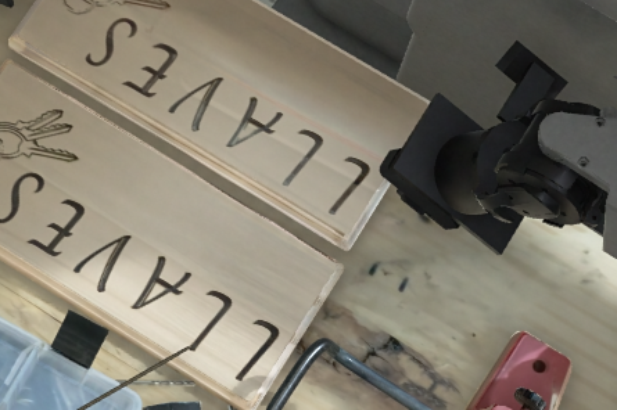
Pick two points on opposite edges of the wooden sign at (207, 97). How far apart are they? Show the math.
Real size ~ 13.0 cm
Edge pixels: (176, 149), (264, 4)
Size in the image = sqrt((264 - 176)**2 + (149 - 4)**2) = 170 px
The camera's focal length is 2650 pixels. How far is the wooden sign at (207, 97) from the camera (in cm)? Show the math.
Distance from the camera = focal length * real size / size in the image = 2650 * 13.0 / 170 = 202.6 cm
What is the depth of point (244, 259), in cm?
190.1
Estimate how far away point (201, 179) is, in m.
1.925
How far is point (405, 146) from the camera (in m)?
1.829
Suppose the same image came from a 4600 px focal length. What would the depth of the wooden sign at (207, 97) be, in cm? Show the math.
Distance from the camera = focal length * real size / size in the image = 4600 * 13.0 / 170 = 351.8 cm
